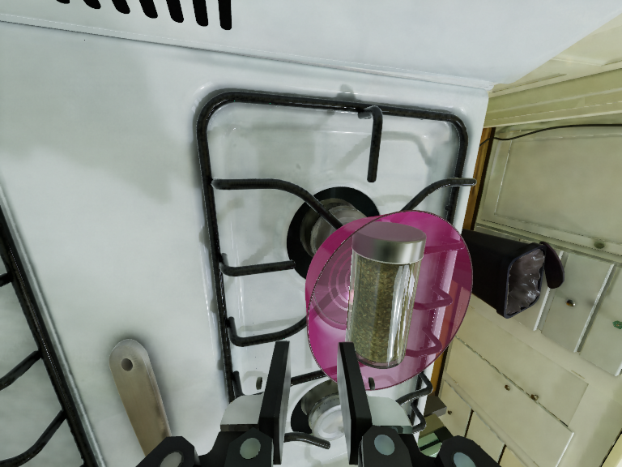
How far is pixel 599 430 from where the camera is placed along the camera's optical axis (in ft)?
3.435

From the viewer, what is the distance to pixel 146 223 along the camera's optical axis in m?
0.156

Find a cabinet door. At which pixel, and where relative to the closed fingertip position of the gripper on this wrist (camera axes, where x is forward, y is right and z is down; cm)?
(542, 431), offset (114.5, 123.6, 100.2)

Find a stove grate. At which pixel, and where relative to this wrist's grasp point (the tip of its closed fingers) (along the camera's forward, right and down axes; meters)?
(16, 277), offset (0.031, -0.180, -0.031)

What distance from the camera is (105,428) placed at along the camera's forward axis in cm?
18.9

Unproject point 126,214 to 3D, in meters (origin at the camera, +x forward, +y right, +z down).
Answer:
(0.152, -0.119, -0.012)

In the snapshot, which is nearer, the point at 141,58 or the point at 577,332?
the point at 141,58

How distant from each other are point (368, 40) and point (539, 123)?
150.8 cm

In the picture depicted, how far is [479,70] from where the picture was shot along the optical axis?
172 mm

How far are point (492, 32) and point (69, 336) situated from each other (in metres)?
0.335

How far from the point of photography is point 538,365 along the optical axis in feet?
4.088

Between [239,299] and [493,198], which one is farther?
[493,198]

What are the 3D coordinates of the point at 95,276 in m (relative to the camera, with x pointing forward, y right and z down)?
(0.156, -0.143, 0.028)

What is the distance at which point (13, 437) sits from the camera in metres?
0.193

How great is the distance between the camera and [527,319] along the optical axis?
1.243 metres

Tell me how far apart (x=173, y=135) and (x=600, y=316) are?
5.284 ft

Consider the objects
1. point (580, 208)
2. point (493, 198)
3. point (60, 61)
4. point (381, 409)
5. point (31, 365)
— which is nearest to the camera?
point (381, 409)

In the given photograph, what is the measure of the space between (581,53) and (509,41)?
3.071 feet

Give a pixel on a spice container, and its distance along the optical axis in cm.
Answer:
(383, 289), 13.7 cm

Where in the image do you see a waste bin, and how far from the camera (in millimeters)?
(517, 262), 1152 millimeters

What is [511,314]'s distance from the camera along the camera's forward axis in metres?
1.153

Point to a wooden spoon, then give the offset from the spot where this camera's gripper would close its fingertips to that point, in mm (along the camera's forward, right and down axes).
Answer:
(141, 414), offset (72, -134, 83)
